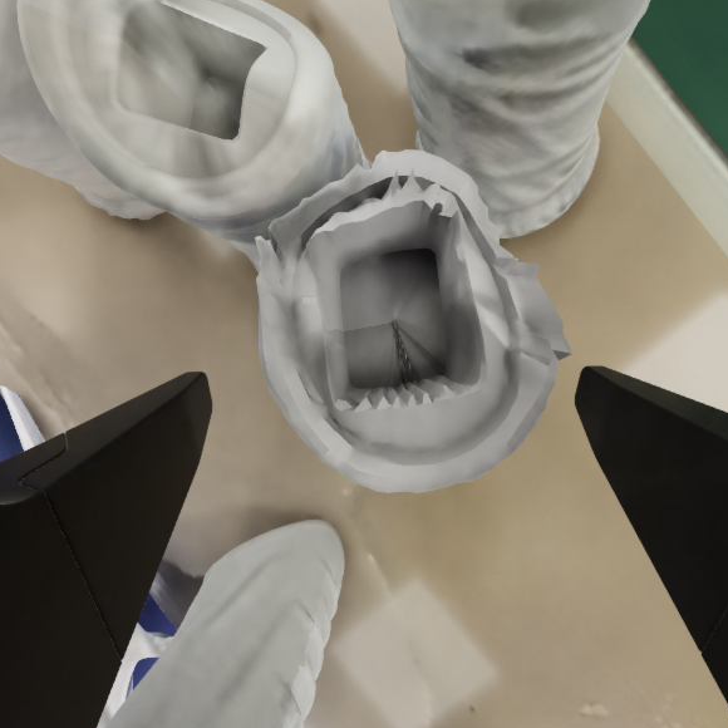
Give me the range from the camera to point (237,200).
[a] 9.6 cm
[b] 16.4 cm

[a]

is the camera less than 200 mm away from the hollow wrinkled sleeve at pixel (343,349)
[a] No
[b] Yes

[b]

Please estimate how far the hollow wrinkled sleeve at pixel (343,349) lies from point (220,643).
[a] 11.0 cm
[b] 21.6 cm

[a]

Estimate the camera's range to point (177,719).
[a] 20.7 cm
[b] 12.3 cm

[b]

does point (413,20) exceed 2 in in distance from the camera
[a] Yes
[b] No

[a]

